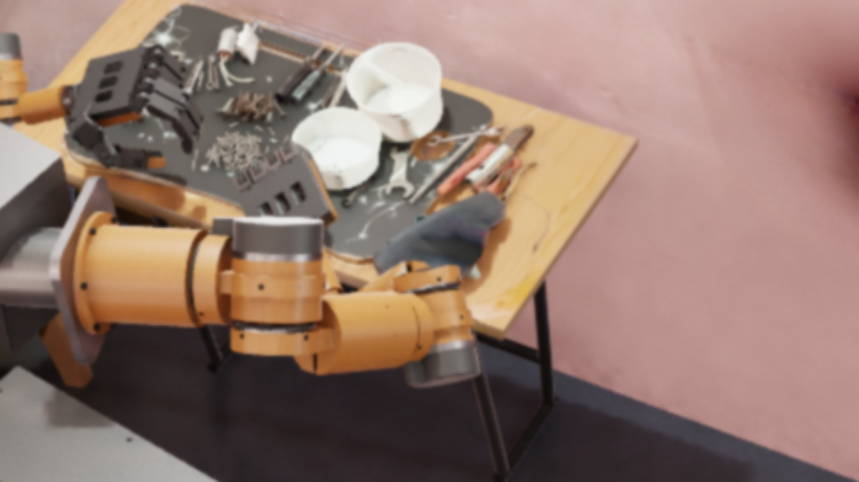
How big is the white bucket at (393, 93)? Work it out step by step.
True size: about 16.7 cm
Edge pixels: (392, 42), (397, 141)
Size in the image = sqrt((397 - 392)^2 + (141 - 42)^2) = 99 px
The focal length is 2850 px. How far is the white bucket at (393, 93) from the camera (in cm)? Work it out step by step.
Depth = focal length * true size / size in the image = 2850 * 16.7 / 99 = 480.8 cm
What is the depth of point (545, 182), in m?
4.569
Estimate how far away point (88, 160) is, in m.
4.663
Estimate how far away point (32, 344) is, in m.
5.418
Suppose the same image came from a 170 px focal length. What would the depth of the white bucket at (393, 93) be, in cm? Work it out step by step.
Depth = focal length * true size / size in the image = 170 * 16.7 / 99 = 28.7 cm
